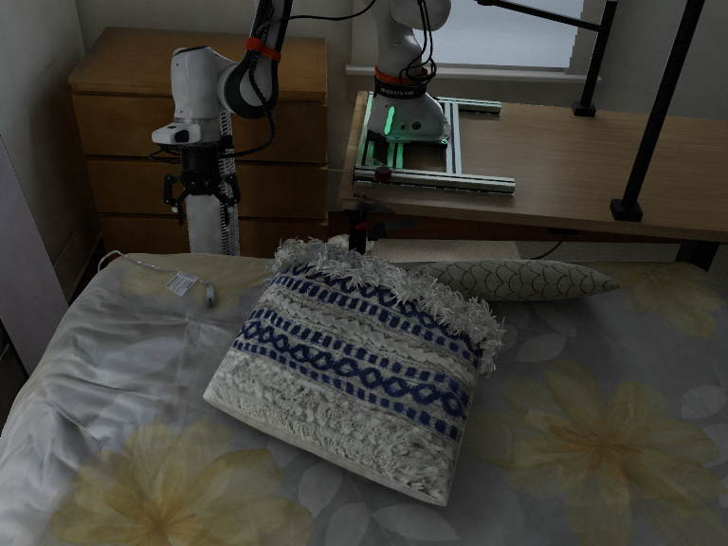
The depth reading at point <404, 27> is 1.7 metres.
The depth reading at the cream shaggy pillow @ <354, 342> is 1.1 metres.
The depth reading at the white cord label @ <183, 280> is 1.5 metres.
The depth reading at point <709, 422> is 1.3 metres.
